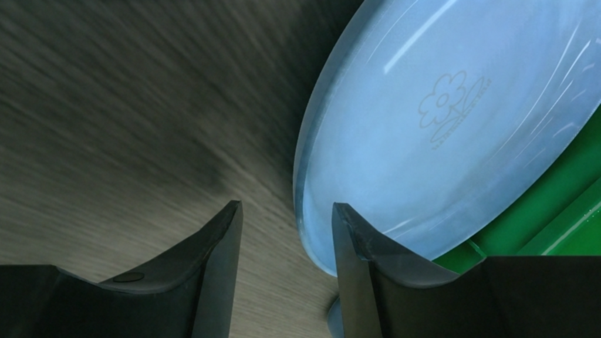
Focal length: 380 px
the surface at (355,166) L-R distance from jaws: right by 30 millimetres
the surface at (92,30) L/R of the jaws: left
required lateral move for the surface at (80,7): left
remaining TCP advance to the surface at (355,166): 33 millimetres
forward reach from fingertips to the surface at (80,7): 8 millimetres
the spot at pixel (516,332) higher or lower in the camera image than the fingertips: lower
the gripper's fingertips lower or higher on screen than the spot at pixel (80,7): lower
